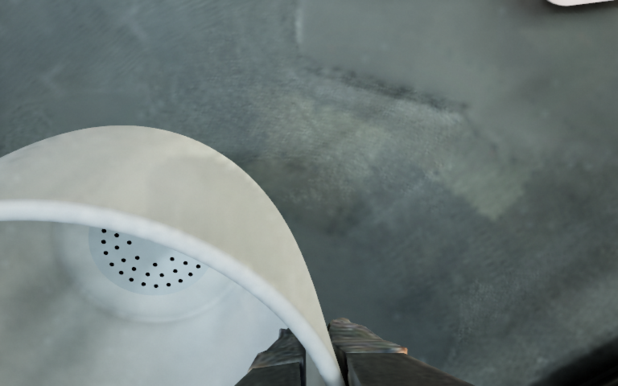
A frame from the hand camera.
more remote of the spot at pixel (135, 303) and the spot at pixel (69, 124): the spot at pixel (69, 124)
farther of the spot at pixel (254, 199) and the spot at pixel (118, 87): the spot at pixel (118, 87)
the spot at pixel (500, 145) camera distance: 29 cm
